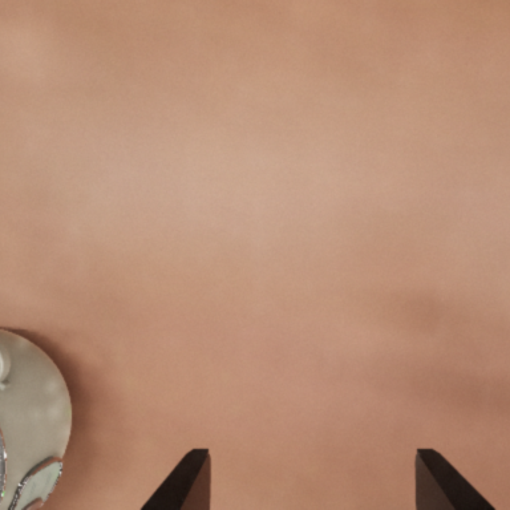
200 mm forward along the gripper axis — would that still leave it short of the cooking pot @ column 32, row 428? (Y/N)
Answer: Y
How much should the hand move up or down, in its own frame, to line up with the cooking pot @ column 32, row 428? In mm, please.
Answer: It's 104 mm down in the gripper's frame.
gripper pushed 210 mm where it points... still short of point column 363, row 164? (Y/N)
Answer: Y
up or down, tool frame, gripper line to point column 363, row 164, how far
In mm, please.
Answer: Approximately 217 mm up.
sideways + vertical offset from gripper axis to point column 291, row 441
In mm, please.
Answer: It's 15 mm left and 157 mm down in the gripper's frame.
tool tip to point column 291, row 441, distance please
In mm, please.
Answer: It measures 433 mm.
